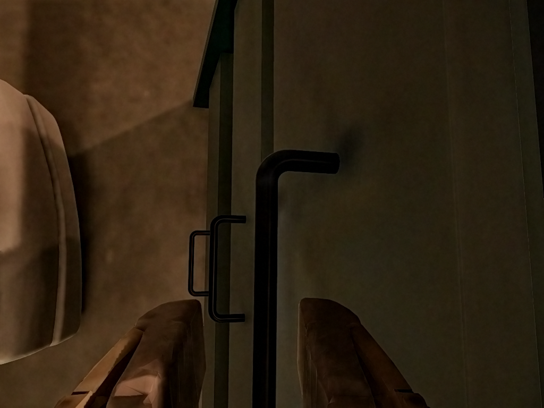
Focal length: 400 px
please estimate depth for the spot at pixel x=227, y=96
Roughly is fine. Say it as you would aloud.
Twenty-two inches
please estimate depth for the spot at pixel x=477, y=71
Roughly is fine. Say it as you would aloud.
Three inches
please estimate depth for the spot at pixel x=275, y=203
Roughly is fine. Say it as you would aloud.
Five inches
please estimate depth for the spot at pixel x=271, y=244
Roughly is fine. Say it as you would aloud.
Five inches
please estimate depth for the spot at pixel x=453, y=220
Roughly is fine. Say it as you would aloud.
Three inches
